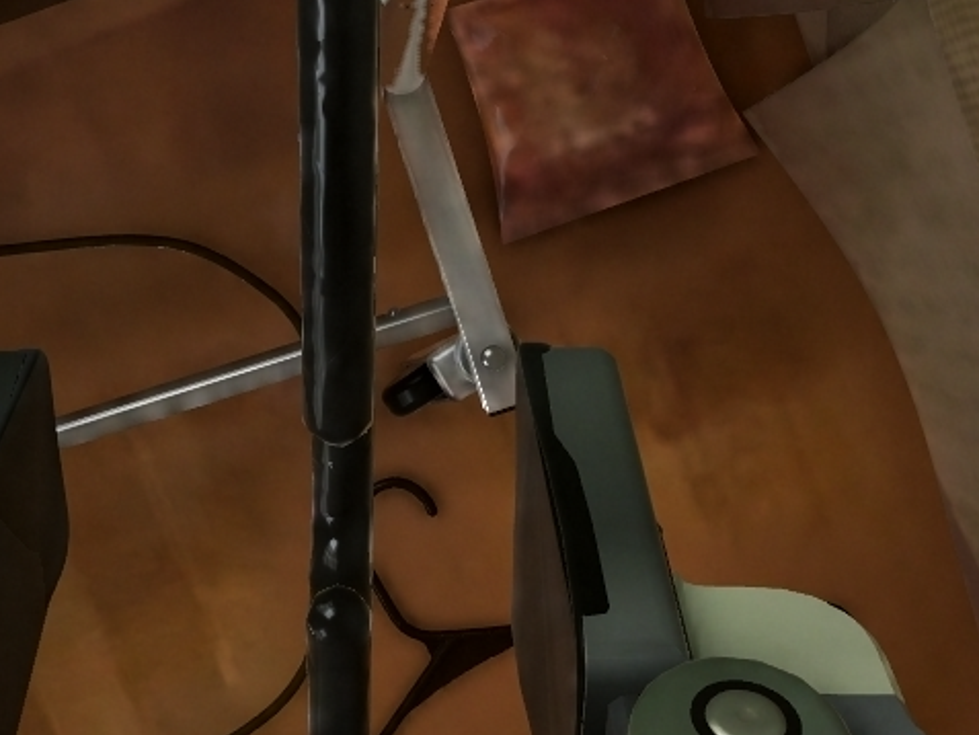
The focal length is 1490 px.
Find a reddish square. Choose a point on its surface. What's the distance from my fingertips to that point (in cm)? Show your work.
Where the fingertips would meet: pixel (283, 441), depth ≈ 12.5 cm
Reddish square: pixel (596, 72), depth ≈ 82.6 cm
Ahead = object depth - fingertip depth = 82.6 - 12.5 = 70.1 cm
Right of the fingertips ≈ 13.1 cm
Down from the fingertips ≈ -13.1 cm
Straight-line distance = √(ahead² + right² + down²) = √(70.1² + 13.1² + (-13.1)²) = 72.5 cm
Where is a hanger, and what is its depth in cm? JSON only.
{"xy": [481, 645], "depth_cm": 87.8}
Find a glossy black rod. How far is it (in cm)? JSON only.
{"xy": [343, 335], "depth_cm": 13.5}
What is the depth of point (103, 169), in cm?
87.2
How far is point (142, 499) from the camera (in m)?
0.879
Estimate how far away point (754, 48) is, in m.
0.869
